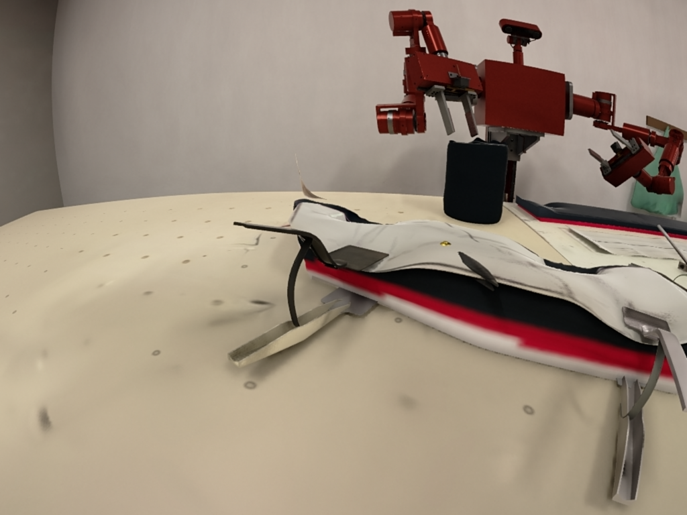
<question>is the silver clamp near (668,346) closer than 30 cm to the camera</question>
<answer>Yes</answer>
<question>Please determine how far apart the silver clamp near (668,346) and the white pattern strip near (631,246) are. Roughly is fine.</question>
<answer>Around 59 cm</answer>
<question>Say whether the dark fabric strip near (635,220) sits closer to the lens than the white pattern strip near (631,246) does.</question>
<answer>No</answer>
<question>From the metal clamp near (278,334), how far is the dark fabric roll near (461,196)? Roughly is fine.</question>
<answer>Around 48 cm</answer>
